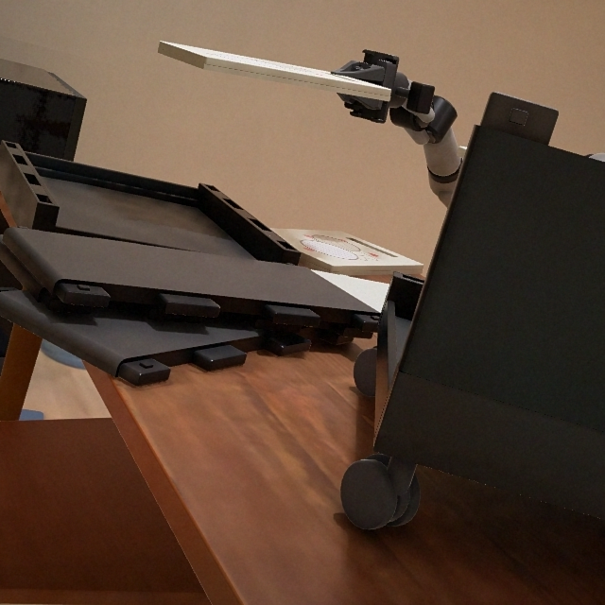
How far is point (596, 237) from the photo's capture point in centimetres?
57.9

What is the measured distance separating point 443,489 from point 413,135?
3.052 ft

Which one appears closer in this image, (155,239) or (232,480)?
(232,480)

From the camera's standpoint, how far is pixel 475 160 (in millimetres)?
576

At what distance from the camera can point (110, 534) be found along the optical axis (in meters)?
1.135

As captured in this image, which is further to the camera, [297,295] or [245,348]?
[297,295]

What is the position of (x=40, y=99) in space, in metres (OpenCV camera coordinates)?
(-0.639, -0.494, 2.385)

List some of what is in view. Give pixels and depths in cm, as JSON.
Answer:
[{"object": "cream panel", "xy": [267, 71], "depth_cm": 123.3}, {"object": "black side panel", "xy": [237, 285], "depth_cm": 99.7}]

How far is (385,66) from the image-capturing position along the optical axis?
1450 mm

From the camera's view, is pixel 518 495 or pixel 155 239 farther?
pixel 155 239

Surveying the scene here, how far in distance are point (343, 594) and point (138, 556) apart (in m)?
0.590

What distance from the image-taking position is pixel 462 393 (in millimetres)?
605

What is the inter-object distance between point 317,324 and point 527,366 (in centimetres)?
40.7

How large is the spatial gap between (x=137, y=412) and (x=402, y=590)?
25.3 centimetres

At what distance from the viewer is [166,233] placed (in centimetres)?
125.7

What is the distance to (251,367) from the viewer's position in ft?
3.007

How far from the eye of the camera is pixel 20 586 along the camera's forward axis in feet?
3.248

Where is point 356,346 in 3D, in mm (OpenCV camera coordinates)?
(60, 49, 1088)
